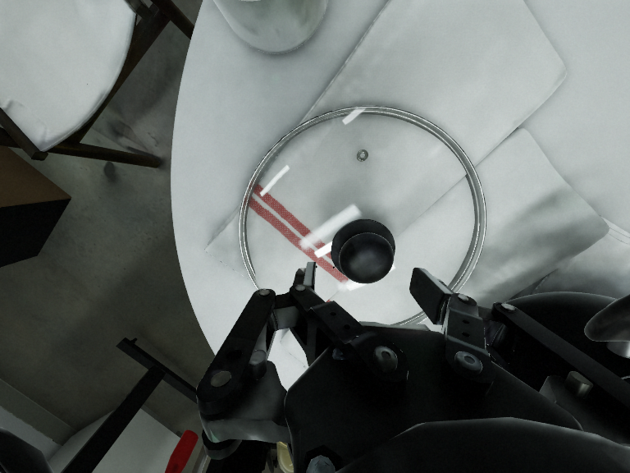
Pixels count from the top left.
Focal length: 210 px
Prompt: Relative distance to fingertips: is the point at (604,89) or the point at (248,465) closer?
Response: The point at (604,89)

Prompt: Left or right of the claw is the point at (291,42)?
Response: Left

Prompt: Vertically, in the tool's frame, how far is it from the tool tip's line to the point at (291,42)?
Response: 17.2 cm up

